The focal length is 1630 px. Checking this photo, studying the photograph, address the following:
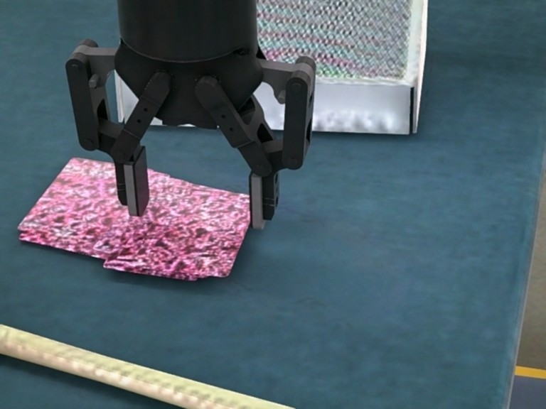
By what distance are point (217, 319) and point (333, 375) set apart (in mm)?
81

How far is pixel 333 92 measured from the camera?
105.5 cm

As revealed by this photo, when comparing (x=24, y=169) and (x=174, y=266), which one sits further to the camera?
(x=24, y=169)

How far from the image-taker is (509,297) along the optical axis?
3.012 feet

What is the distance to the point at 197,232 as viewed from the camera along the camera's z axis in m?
0.957

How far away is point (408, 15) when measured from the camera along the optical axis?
1.074 metres

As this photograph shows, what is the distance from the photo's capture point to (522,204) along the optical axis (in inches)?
39.24

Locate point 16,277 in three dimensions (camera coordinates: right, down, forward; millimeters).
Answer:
(-148, 43, 943)

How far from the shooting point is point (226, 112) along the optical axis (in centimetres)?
88.8

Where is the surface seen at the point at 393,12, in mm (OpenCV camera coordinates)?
(80, -127, 1076)

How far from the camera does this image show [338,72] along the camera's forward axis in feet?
3.455

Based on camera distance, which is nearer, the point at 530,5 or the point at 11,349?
the point at 11,349

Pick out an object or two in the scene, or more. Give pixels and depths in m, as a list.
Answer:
- wooden drumstick [119,373]: 0.846 m
- pink card [190,230]: 0.959 m

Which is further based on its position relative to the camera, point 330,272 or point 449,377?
point 330,272

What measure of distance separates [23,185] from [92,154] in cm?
5.4

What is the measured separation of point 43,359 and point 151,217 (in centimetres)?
14.3

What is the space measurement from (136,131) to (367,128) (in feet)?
0.692

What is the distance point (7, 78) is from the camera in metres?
1.142
